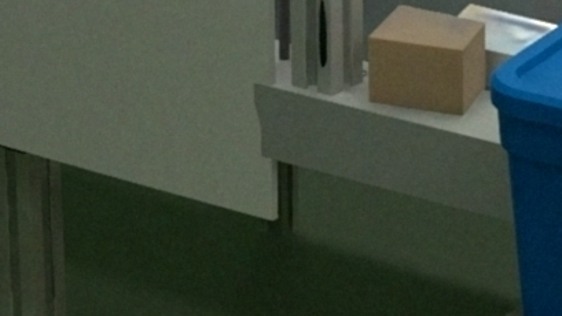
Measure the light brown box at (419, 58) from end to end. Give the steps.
True span ≈ 6.8 cm
Edge pixels: (368, 51), (484, 68)
Apparent span = √((484 − 368)² + (68 − 51)²) = 117 px
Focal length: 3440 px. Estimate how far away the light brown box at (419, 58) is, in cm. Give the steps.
Distance from the camera = focal length × true span ÷ apparent span = 3440 × 6.8 ÷ 117 = 199.9 cm
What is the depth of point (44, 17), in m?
2.03
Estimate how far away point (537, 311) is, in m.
1.65
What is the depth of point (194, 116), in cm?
197.9
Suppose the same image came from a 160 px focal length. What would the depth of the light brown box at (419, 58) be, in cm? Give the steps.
Distance from the camera = focal length × true span ÷ apparent span = 160 × 6.8 ÷ 117 = 9.3 cm
